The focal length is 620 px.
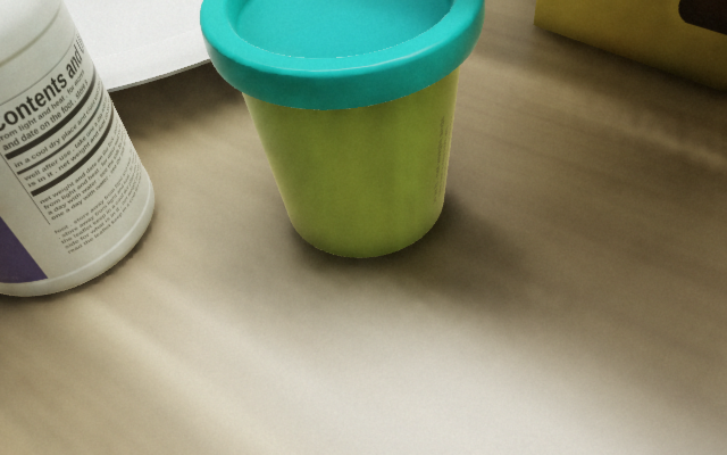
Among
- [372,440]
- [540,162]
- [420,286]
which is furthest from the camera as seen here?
[540,162]

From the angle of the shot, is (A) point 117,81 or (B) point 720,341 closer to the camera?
(B) point 720,341

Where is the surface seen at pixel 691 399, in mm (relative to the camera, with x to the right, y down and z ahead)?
(59, 31, 113)

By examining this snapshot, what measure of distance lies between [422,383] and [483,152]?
2.63 inches

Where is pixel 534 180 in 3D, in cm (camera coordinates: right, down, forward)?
(4.2, -1.2, 15.2)

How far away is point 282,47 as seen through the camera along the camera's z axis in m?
0.11

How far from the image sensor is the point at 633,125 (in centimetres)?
16.2

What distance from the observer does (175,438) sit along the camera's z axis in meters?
0.12

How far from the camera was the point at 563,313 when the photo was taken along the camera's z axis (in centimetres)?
12.7

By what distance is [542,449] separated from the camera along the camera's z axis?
0.11 metres

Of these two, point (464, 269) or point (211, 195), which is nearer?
point (464, 269)

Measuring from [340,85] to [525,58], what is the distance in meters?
0.11

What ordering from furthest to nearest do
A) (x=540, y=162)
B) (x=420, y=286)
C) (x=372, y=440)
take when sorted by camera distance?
(x=540, y=162) > (x=420, y=286) > (x=372, y=440)

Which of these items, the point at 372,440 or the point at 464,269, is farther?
the point at 464,269

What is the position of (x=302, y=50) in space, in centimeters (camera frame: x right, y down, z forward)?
(-1.1, -3.1, 10.9)

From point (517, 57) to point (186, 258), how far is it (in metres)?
0.11

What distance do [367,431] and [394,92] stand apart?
0.199ft

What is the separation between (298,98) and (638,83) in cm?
11.6

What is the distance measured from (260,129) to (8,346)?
0.239 ft

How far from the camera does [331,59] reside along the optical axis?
9.8cm

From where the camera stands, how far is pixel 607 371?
0.386ft

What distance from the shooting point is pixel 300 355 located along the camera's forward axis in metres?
0.13

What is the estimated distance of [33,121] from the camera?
0.373 ft
